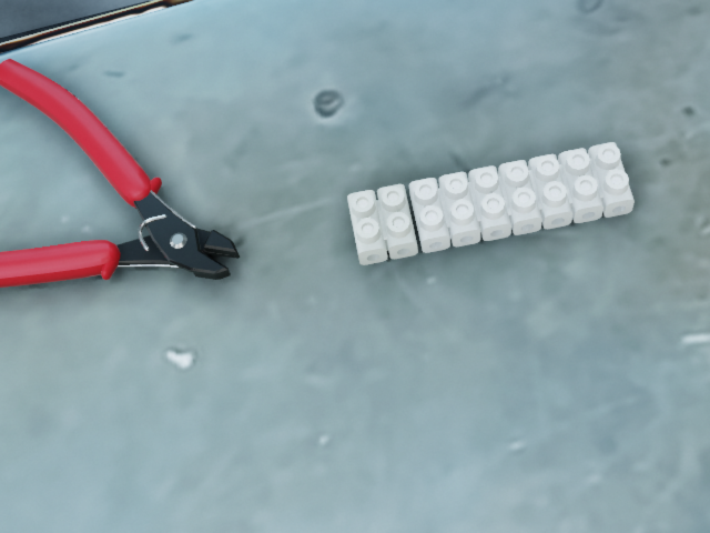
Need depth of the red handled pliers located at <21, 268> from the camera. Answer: 40.8 cm
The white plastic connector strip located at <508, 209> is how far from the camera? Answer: 40.1 cm
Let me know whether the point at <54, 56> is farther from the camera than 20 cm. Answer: yes
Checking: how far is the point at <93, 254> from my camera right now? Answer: 40.7 cm
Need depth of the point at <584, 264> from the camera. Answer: 40.0 cm
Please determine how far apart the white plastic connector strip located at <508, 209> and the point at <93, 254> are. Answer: 14.7 cm
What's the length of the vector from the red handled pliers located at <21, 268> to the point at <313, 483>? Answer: 13.0 cm
